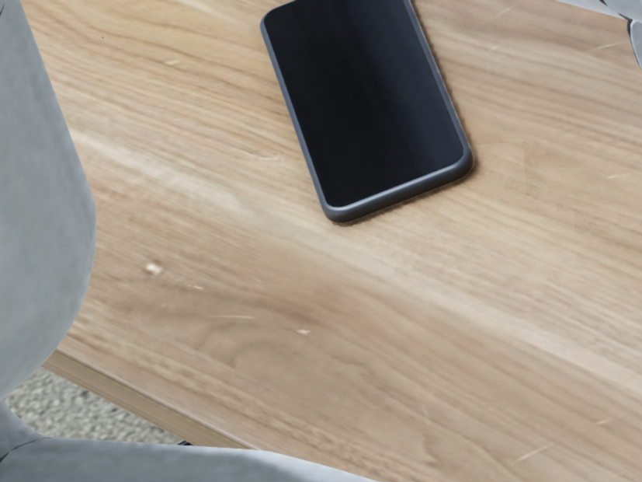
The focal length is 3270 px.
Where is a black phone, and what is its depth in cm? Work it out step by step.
Position in the image: (366, 148)
Opposite edges: (292, 122), (437, 66)
Size in pixels = √((437 - 292)² + (122 - 66)²) = 155 px
Actual size ≈ 7.6 cm
Depth = focal length × actual size / size in pixels = 3270 × 7.6 / 155 = 160.3 cm
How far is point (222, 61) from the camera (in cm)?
166.2
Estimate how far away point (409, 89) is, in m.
1.588
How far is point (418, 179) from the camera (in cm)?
153.8
